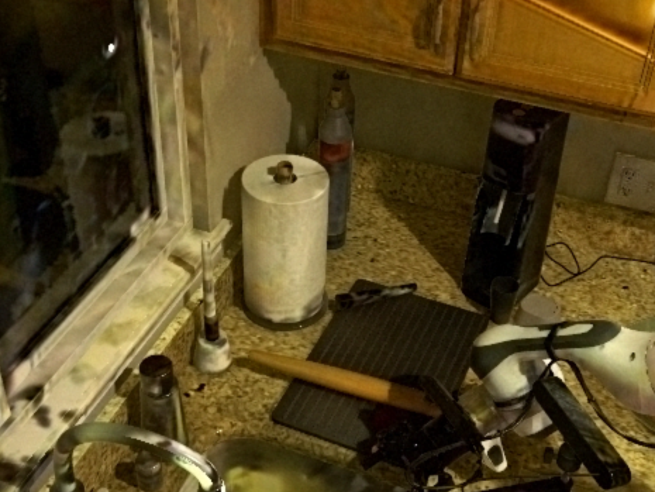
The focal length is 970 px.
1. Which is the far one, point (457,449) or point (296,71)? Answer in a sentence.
Point (296,71) is the more distant one.
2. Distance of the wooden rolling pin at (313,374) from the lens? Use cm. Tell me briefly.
Looks like 173 centimeters.
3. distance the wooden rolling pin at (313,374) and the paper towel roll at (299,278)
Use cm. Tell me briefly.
Close to 19 centimeters.
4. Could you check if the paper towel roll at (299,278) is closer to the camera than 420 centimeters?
Yep
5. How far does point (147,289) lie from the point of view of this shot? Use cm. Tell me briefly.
Looks like 166 centimeters.
